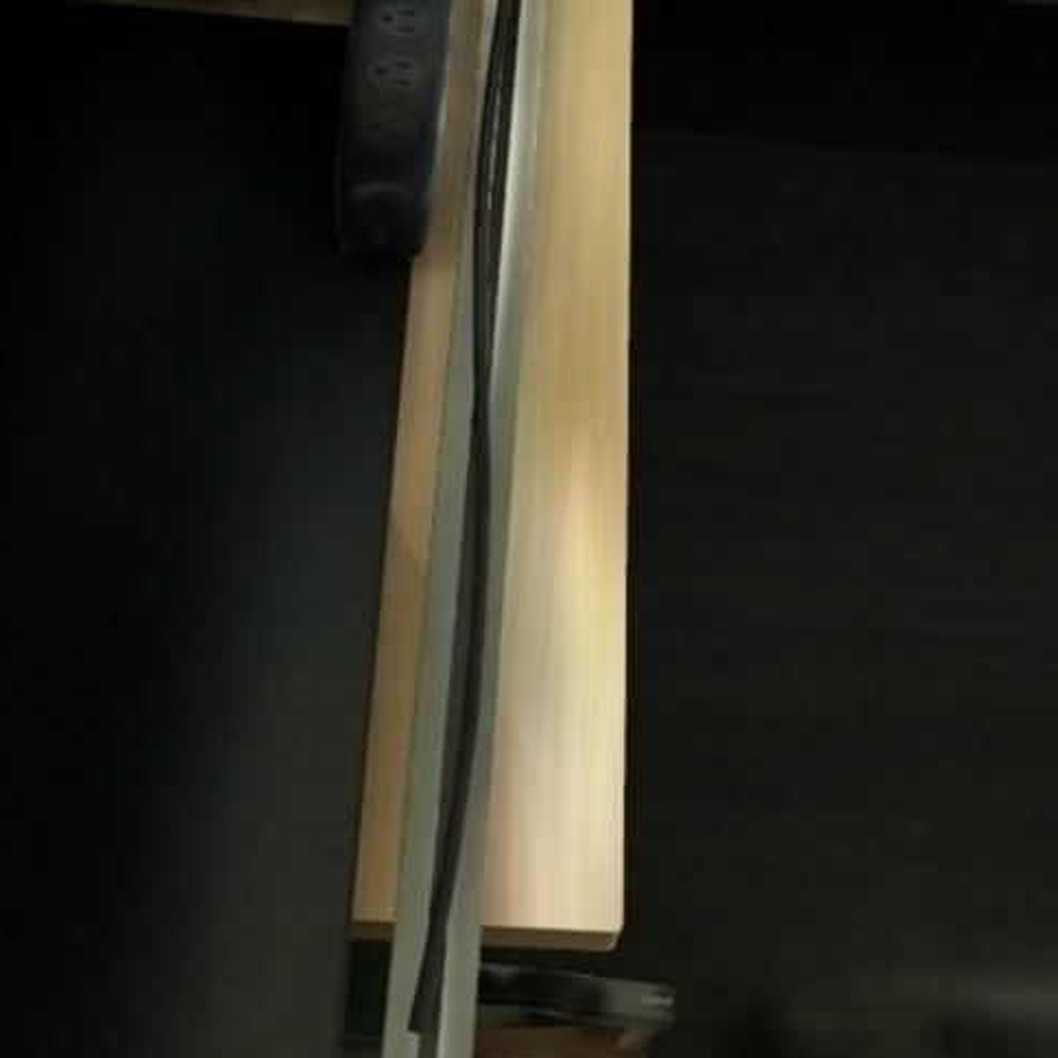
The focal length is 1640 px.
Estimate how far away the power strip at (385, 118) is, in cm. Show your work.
Physical size ≈ 5.4 cm
Edge pixels: (340, 114), (442, 125)
Apparent size = sqrt((442 - 340)^2 + (125 - 114)^2) = 103 px
Distance = focal length * physical size / apparent size = 1640 * 5.4 / 103 = 86.0 cm
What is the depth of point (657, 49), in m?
2.055
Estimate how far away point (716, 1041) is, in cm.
148.5
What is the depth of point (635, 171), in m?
1.958
